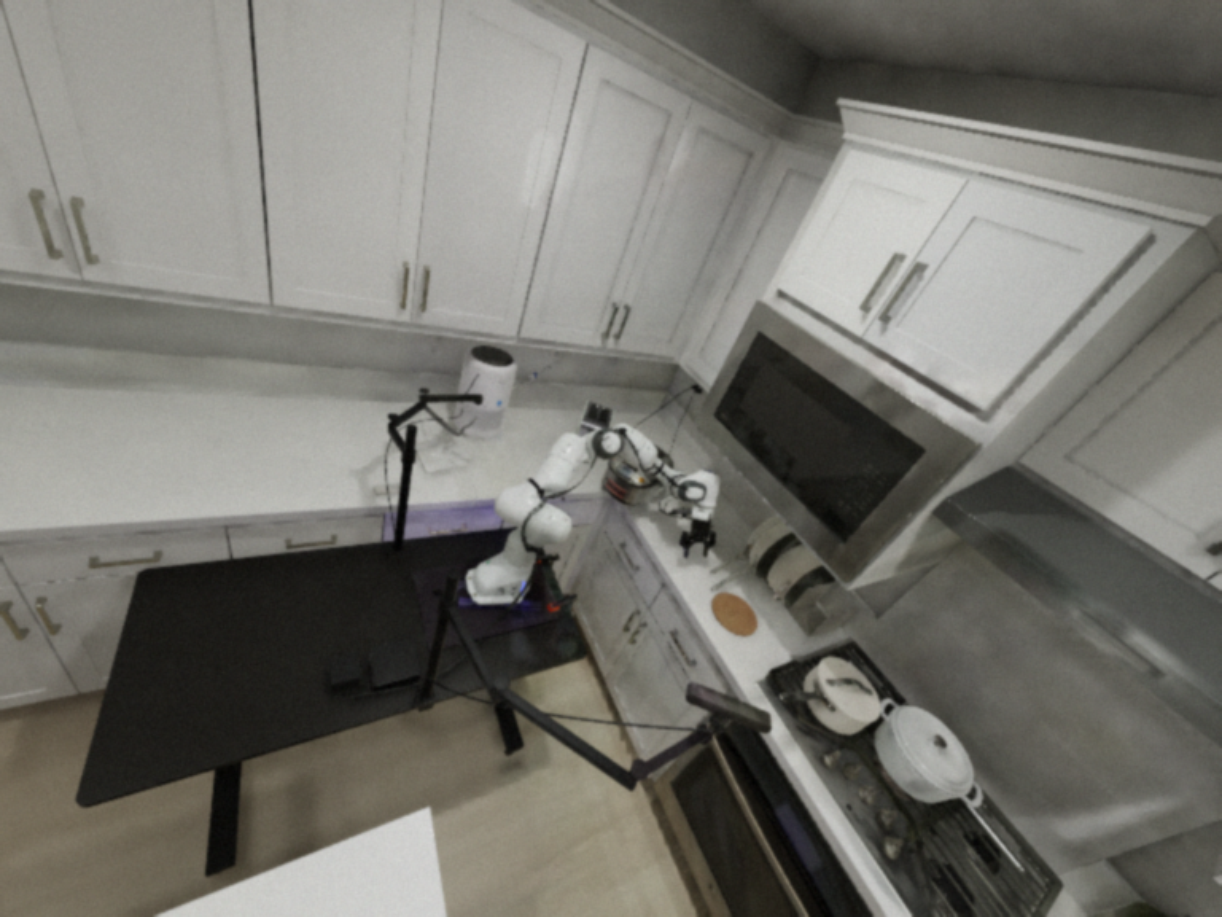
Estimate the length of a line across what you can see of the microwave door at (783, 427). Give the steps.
Actual size ≈ 31.5 cm
Edge pixels: (759, 458), (824, 377)
Size in pixels = √((824 − 759)² + (458 − 377)²) = 104 px
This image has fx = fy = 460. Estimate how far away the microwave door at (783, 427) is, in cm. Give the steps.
Distance from the camera = focal length × actual size / size in pixels = 460 × 31.5 / 104 = 139.3 cm
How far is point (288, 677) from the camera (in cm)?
123.0
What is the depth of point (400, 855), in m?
0.918
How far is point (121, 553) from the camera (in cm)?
132.7
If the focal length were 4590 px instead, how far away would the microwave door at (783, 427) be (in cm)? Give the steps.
Distance from the camera = focal length × actual size / size in pixels = 4590 × 31.5 / 104 = 1390.2 cm
